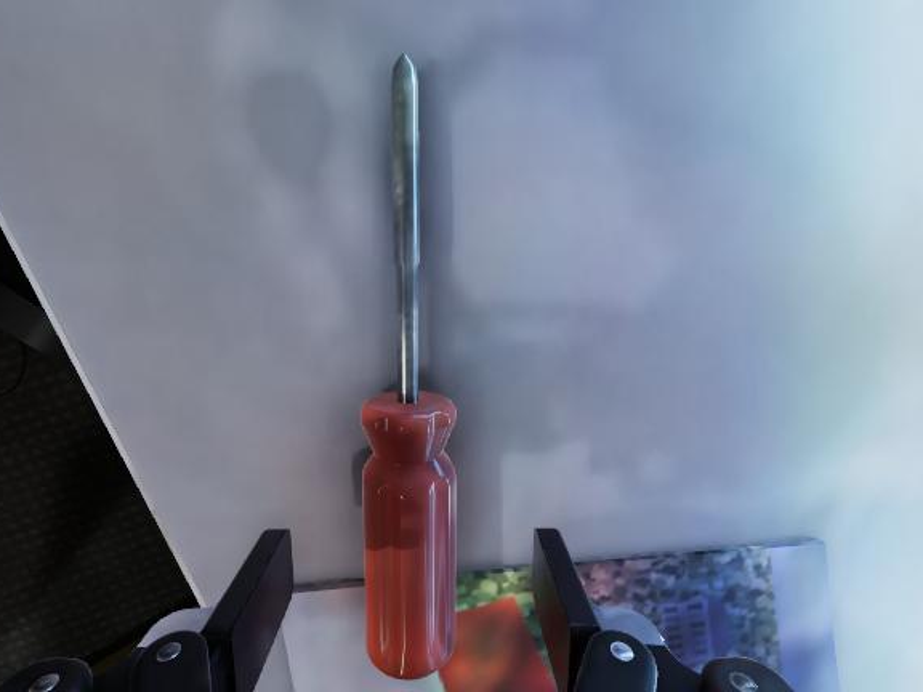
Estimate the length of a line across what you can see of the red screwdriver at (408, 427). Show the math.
Real size ≈ 17.9 cm
Edge pixels: (408, 56), (408, 680)
Size in pixels = 680 − 56 = 624 px
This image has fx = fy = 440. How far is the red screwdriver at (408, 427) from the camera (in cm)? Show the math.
Depth = focal length × real size ÷ size in pixels = 440 × 17.9 ÷ 624 = 12.6 cm
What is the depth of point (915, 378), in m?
0.19
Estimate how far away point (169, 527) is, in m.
0.15
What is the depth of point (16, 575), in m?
0.90
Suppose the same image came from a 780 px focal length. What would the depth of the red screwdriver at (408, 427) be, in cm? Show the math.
Depth = focal length × real size ÷ size in pixels = 780 × 17.9 ÷ 624 = 22.4 cm
